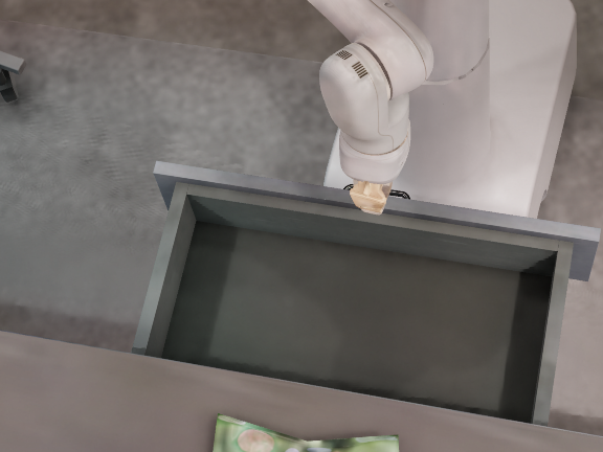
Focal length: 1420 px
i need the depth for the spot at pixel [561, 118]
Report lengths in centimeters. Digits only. 258
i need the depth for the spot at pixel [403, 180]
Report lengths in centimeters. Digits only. 234
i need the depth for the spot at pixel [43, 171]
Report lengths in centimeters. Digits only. 277
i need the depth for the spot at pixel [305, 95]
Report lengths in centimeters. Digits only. 279
